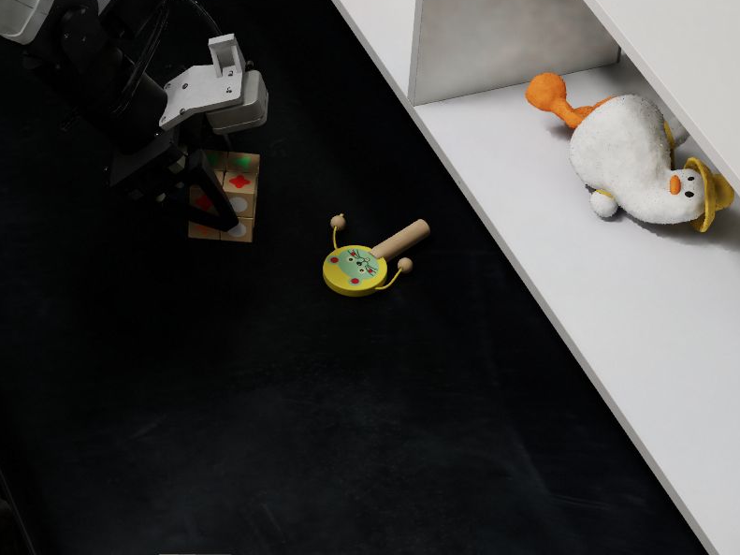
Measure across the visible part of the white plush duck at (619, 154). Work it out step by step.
True size ≈ 7.8 cm
Edges: (583, 183), (664, 119)
Apparent size = √((664 - 583)² + (183 - 119)²) = 103 px
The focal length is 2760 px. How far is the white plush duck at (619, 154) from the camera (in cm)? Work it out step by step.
Depth = focal length × true size / apparent size = 2760 × 7.8 / 103 = 209.0 cm
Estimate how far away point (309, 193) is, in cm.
223.9
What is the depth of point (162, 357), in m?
2.079
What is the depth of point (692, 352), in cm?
198.2
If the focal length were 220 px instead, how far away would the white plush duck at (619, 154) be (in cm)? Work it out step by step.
Depth = focal length × true size / apparent size = 220 × 7.8 / 103 = 16.7 cm
